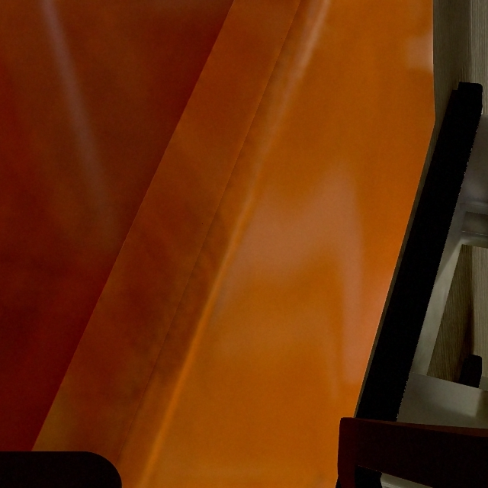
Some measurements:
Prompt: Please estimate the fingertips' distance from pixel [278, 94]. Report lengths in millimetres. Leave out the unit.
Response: 112

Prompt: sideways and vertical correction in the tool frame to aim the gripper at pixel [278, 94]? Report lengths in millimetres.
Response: 44 to the right, then 80 up

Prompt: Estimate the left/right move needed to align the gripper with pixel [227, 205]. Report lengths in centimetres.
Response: 2.6 to the right

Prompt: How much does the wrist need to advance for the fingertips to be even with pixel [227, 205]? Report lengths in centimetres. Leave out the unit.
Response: 3.6

